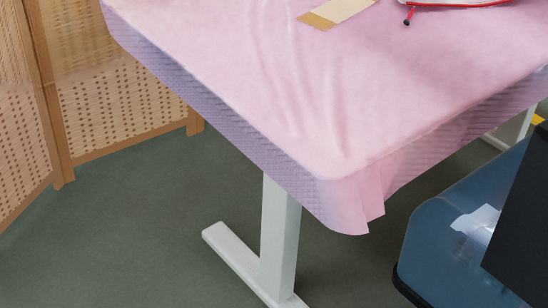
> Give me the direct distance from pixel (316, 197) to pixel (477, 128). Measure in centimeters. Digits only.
34.8
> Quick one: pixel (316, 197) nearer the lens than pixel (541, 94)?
Yes.
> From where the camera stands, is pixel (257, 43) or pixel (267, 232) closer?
pixel (257, 43)
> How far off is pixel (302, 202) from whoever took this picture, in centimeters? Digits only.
91.9
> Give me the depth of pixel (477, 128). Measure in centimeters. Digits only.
104.6
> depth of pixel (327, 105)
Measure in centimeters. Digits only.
96.8
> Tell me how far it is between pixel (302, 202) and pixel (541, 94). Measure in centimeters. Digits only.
53.5
